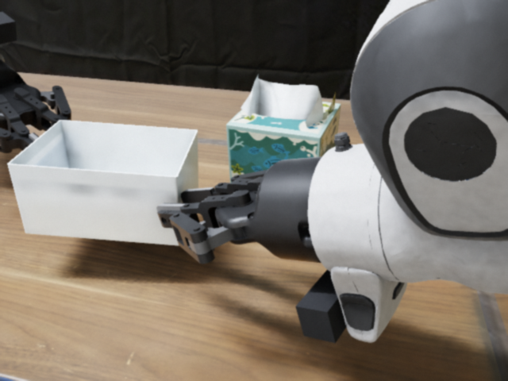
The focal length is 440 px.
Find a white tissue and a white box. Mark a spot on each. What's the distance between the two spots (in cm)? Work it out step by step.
White tissue: at (261, 95), depth ≈ 52.9 cm
White box: at (148, 165), depth ≈ 51.8 cm
Offset in the image plane ≈ 15.9 cm
Depth offset = 52.9 - 51.8 = 1.1 cm
Total distance = √(offset in the image plane² + depth offset²) = √(15.9² + 1.1²) = 15.9 cm
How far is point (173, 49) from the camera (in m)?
0.967
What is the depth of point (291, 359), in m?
0.388
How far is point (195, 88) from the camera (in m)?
0.989
